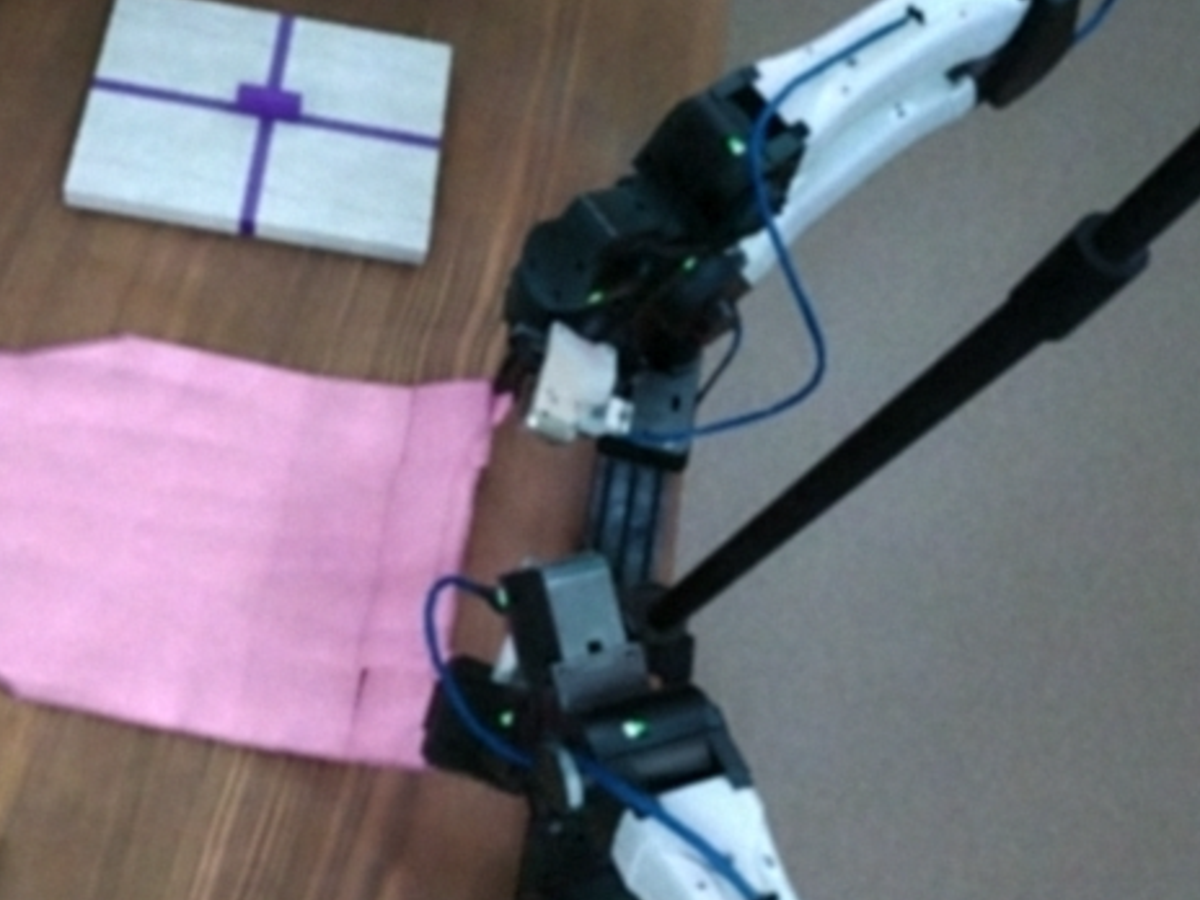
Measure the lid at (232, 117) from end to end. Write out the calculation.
Real size ≈ 30.3 cm
Edges: (91, 94), (436, 152)
Size in the image = √((436 − 91)² + (152 − 94)²) = 350 px
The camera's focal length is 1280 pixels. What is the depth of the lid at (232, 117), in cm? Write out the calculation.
Distance = focal length × real size ÷ size in the image = 1280 × 30.3 ÷ 350 = 110.8 cm
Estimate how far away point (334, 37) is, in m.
1.167
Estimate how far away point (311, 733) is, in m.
0.900
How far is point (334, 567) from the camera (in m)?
0.959
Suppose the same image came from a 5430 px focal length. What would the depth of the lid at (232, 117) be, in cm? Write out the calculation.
Distance = focal length × real size ÷ size in the image = 5430 × 30.3 ÷ 350 = 470.1 cm
